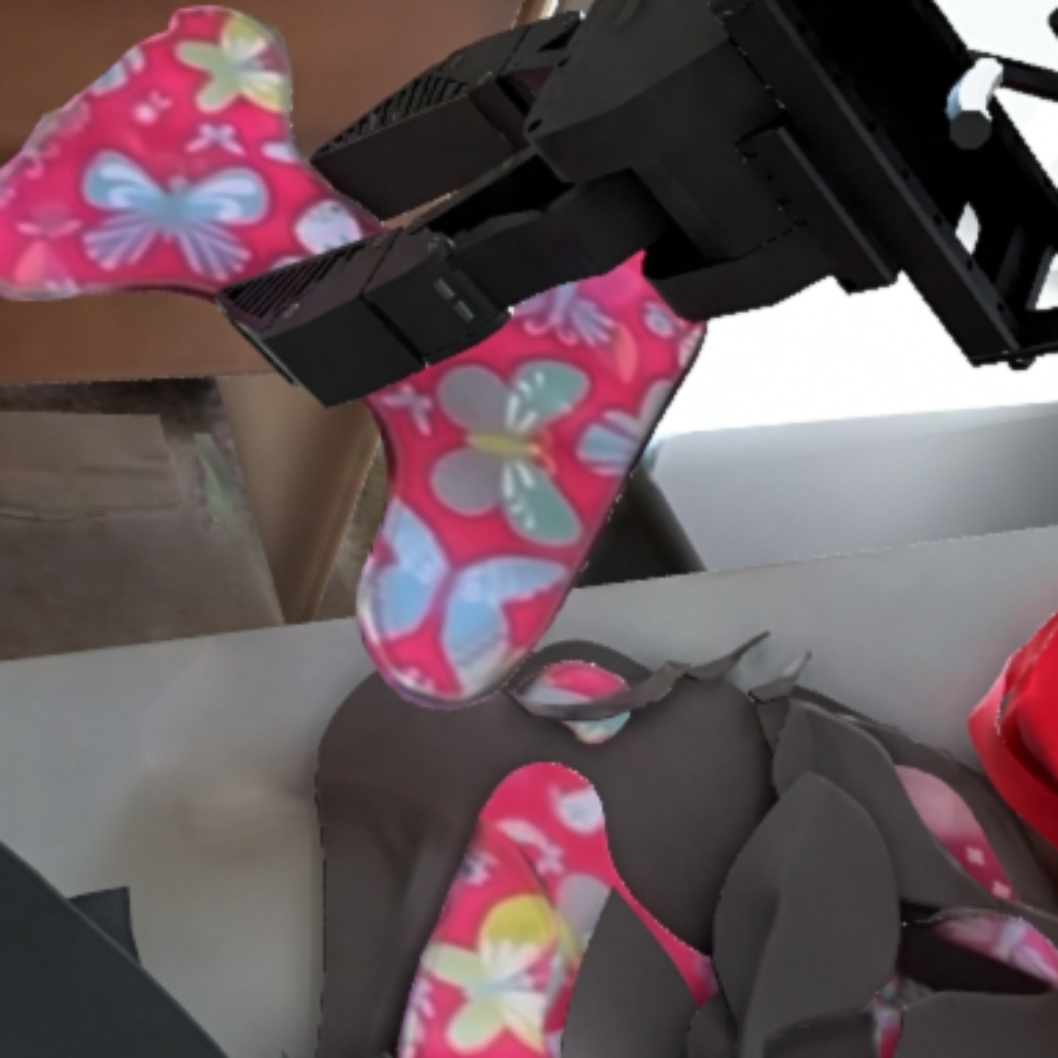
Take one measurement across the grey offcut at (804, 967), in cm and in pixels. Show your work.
Actual size ≈ 5.0 cm
Edge pixels: (713, 922), (869, 1000)
Apparent size = √((869 − 713)² + (1000 − 922)²) = 174 px
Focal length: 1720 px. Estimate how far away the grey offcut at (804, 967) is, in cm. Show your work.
Distance from the camera = focal length × actual size / apparent size = 1720 × 5.0 / 174 = 49.4 cm
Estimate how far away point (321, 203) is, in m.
0.483
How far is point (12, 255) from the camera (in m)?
0.444
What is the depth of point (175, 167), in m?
0.477
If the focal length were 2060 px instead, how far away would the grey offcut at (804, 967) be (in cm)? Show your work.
Distance from the camera = focal length × actual size / apparent size = 2060 × 5.0 / 174 = 59.2 cm
